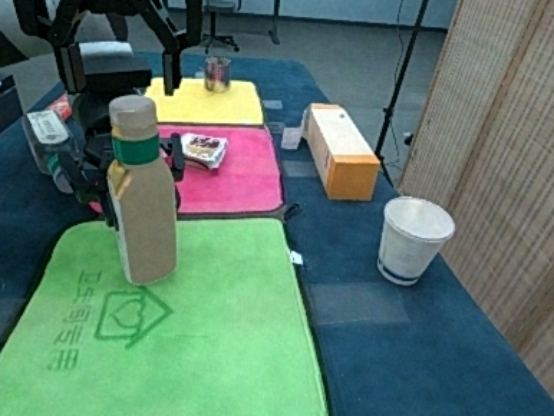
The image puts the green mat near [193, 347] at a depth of 365 millimeters.
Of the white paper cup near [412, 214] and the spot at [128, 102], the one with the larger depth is the white paper cup near [412, 214].
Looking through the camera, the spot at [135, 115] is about 292 millimeters away.
